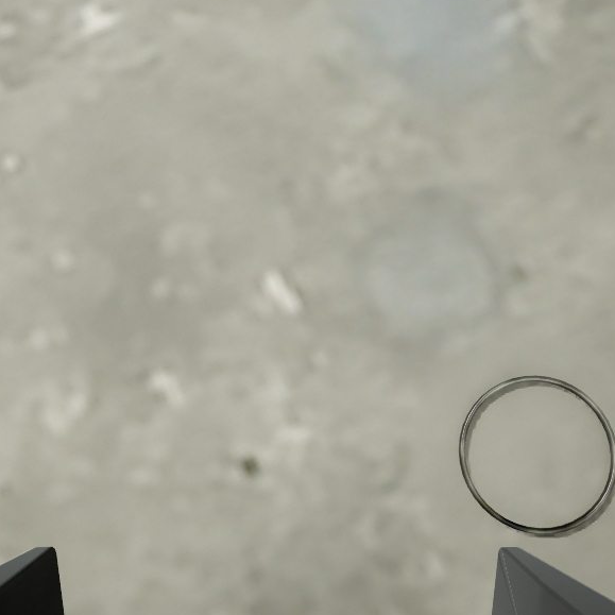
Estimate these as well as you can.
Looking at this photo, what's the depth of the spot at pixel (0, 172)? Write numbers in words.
One hundred eighty-six millimetres.

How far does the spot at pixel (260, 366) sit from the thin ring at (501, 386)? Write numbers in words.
Fifty-nine millimetres.

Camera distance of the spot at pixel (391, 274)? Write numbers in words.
One hundred seventy-six millimetres.

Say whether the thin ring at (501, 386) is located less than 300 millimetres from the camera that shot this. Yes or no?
Yes.

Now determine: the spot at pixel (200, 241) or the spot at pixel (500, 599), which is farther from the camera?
The spot at pixel (200, 241).

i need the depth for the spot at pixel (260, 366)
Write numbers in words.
One hundred seventy-three millimetres.

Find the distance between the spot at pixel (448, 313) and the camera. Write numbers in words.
One hundred seventy-three millimetres.

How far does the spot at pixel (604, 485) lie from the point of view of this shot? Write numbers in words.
One hundred sixty-four millimetres.

